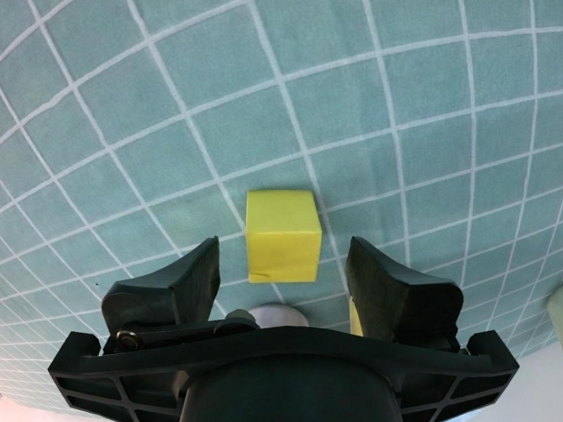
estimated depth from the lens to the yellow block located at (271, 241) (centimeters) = 14
